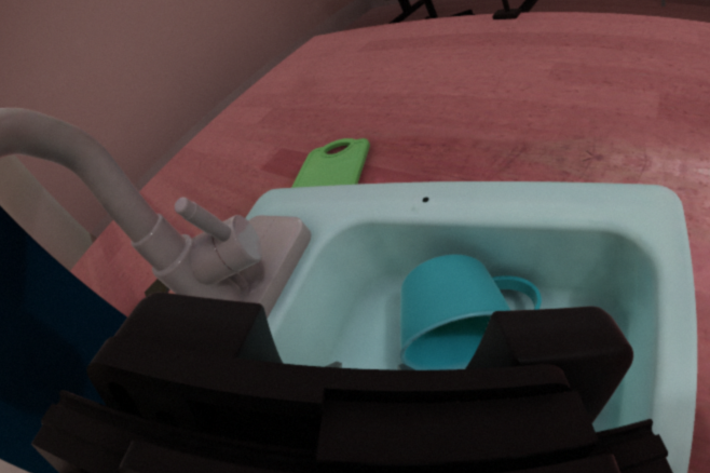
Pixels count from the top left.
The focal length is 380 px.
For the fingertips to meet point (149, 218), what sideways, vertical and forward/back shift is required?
100 mm left, then 57 mm up, then 25 mm forward
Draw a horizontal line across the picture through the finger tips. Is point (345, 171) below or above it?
above
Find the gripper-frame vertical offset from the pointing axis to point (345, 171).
17 mm down
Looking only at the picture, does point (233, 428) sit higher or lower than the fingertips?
lower
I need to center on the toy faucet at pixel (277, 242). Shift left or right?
left
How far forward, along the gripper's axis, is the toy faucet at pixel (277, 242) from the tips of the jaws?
about 72 mm
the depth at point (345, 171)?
about 424 mm
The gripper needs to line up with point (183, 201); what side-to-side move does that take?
74 mm left
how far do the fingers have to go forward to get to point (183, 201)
about 16 mm
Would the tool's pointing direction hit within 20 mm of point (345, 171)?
no
